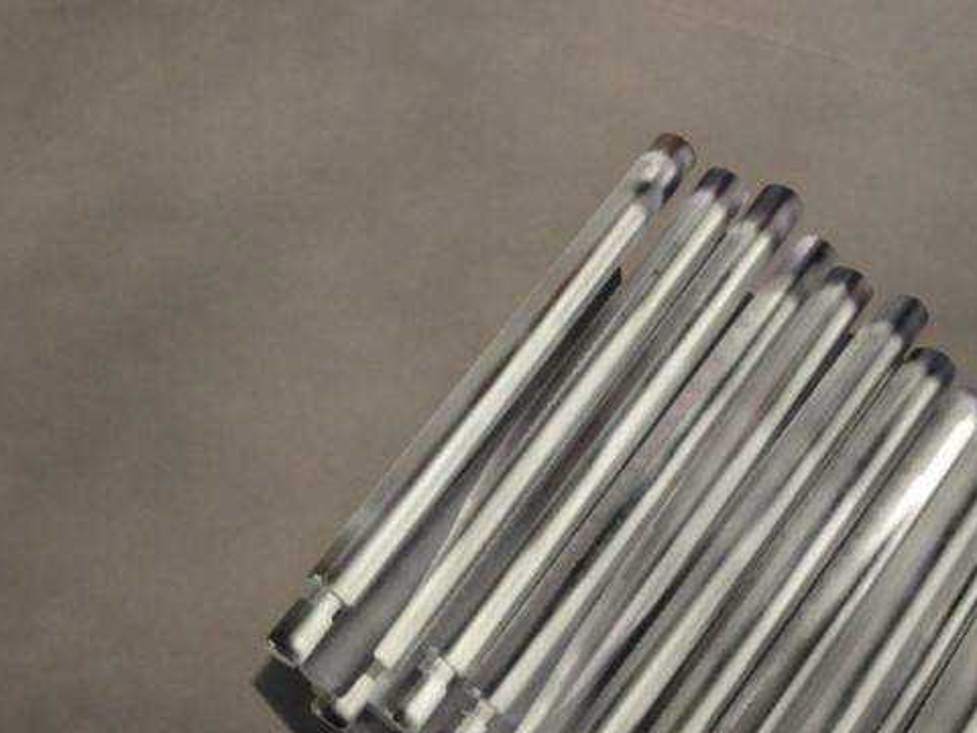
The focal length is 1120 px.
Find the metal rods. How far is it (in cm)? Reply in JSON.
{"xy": [497, 377], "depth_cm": 26.2}
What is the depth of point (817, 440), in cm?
26.8
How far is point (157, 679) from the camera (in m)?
1.498
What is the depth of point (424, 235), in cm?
188.6
